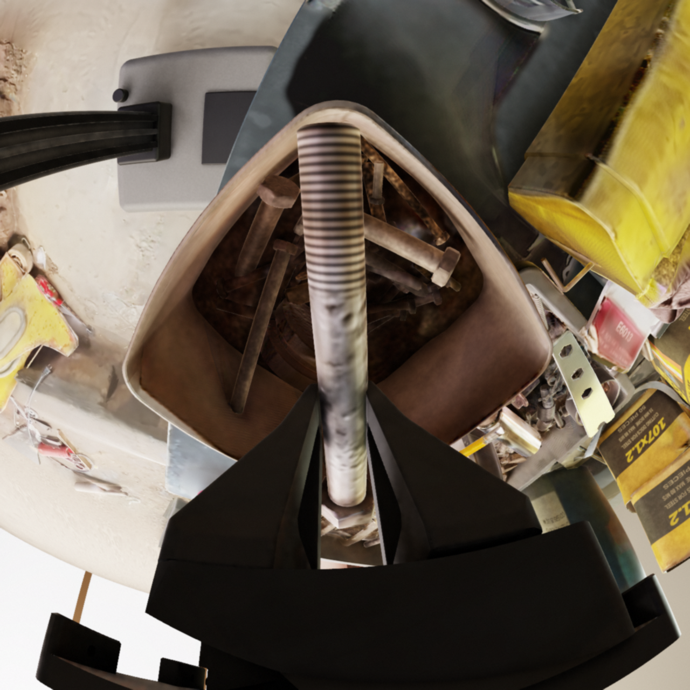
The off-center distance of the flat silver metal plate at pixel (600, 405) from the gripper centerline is 23 centimeters right.
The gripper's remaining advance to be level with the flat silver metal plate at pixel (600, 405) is 7 centimeters.
